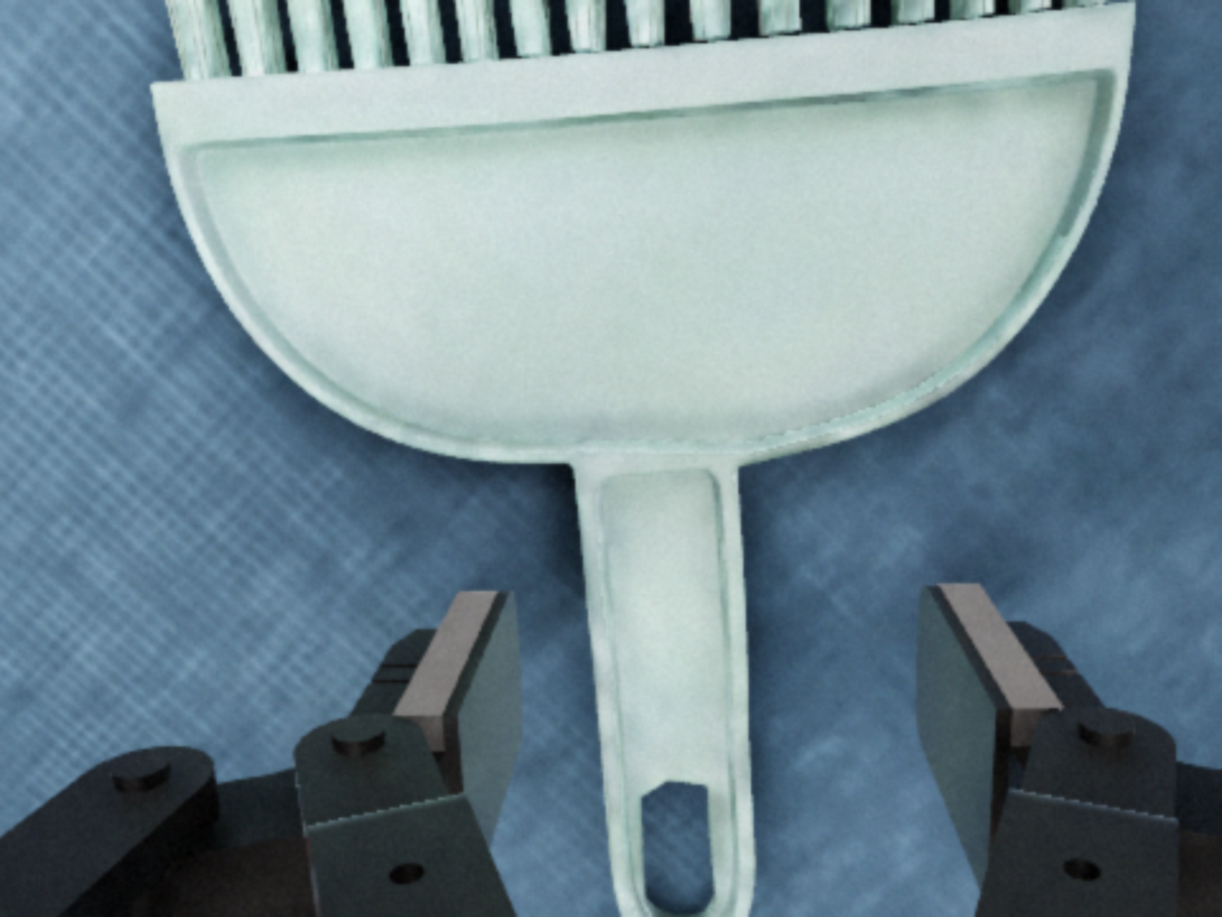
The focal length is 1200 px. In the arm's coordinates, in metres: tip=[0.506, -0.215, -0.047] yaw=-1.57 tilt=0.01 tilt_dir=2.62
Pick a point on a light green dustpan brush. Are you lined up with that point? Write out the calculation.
Light green dustpan brush: at (673, 324)
Going straight down, the gripper lands at: (715, 617)
Offset right in the image ≈ -0.005 m
Offset up in the image ≈ 0.042 m
Image right, in the arm's axes = (cos(yaw), sin(yaw)) = (cos(-1.57), sin(-1.57)) = (0.001, -1.000)
Image up, in the arm's axes = (-sin(yaw), cos(yaw)) = (1.000, 0.001)
Move = offset right * image right + offset up * image up = -0.005 * (0.001, -1.000) + 0.042 * (1.000, 0.001) = (0.042, 0.005) m
Target = tip + move = (0.506, -0.215) + (0.042, 0.005) = (0.548, -0.210) m
Length of the move = sqrt(0.042^2 + 0.005^2) = 0.042 m
Lined up (within 0.02 m)? 0.042 >= 0.02, so no
